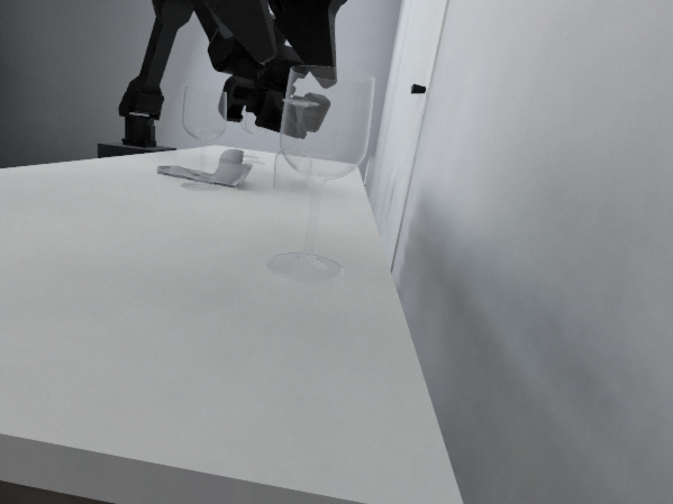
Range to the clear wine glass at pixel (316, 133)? around 20.6 cm
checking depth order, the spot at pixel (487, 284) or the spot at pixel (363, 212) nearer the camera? the spot at pixel (363, 212)
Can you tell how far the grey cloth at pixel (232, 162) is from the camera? around 53.6 cm
